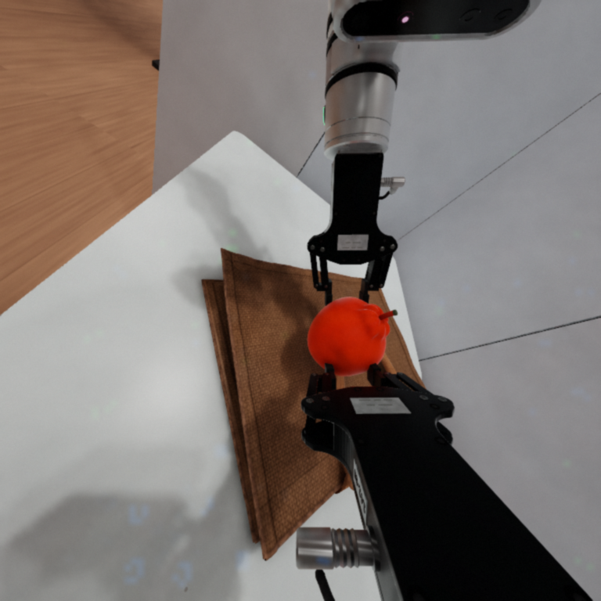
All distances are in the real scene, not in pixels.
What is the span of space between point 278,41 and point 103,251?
0.521m

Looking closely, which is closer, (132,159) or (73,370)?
(73,370)

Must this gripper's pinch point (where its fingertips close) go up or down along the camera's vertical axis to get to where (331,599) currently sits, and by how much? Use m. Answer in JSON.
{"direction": "down", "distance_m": 0.033}

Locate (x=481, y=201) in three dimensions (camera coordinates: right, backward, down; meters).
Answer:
(0.480, -0.532, -0.262)

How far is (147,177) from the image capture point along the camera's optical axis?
3.766 ft

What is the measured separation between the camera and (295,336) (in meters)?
0.260

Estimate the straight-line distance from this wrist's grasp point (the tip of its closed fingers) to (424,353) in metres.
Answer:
0.385

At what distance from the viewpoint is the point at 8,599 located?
10.9 centimetres

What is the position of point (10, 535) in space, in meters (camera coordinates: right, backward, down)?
(-0.170, -0.117, 0.138)

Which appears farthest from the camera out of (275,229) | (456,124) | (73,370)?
(456,124)

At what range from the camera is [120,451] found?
0.155 metres

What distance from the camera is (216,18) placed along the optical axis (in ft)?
1.315

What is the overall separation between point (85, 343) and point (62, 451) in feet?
0.256

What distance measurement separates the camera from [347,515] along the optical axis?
0.229m

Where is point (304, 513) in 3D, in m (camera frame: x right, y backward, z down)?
(0.004, -0.180, 0.192)

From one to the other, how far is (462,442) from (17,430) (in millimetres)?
549

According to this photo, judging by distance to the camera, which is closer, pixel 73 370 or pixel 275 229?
pixel 73 370

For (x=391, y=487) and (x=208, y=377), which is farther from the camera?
(x=208, y=377)

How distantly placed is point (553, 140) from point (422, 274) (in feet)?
1.243

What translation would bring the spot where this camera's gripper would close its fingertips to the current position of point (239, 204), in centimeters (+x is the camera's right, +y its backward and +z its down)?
(-15.8, -17.2, -24.0)

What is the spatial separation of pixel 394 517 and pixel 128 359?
0.221 m

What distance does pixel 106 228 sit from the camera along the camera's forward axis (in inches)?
35.62

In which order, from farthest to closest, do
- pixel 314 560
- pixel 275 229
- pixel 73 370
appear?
pixel 275 229, pixel 73 370, pixel 314 560

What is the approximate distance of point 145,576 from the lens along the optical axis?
13.7cm

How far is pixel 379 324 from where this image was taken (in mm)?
177

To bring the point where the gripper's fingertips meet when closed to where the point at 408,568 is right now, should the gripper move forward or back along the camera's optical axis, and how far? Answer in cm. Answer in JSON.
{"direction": "back", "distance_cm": 14.0}

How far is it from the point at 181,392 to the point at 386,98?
0.304 metres
